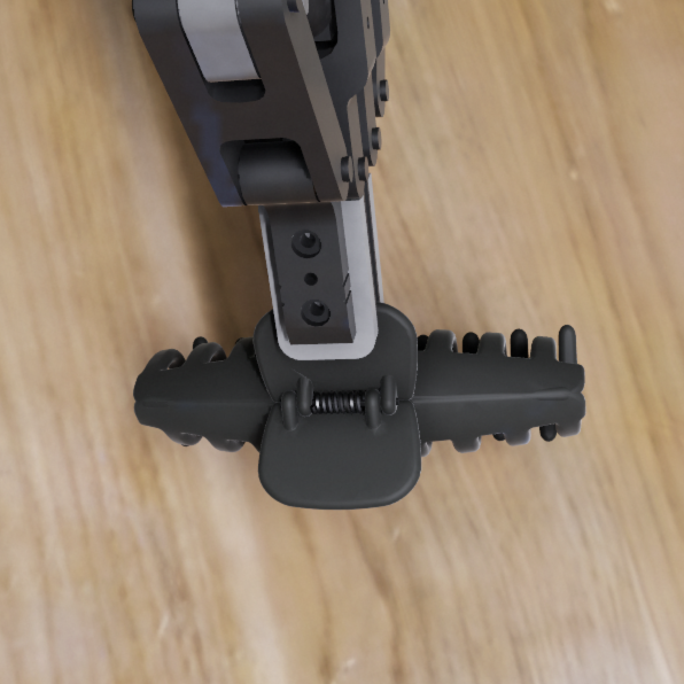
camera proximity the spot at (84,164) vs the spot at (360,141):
the spot at (360,141)
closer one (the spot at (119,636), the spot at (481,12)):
the spot at (119,636)
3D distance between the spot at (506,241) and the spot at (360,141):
15.2 cm
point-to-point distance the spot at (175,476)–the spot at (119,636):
4.9 cm
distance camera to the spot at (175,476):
38.7 cm
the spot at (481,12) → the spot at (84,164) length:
14.4 cm
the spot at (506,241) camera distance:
40.8 cm
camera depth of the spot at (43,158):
42.4 cm
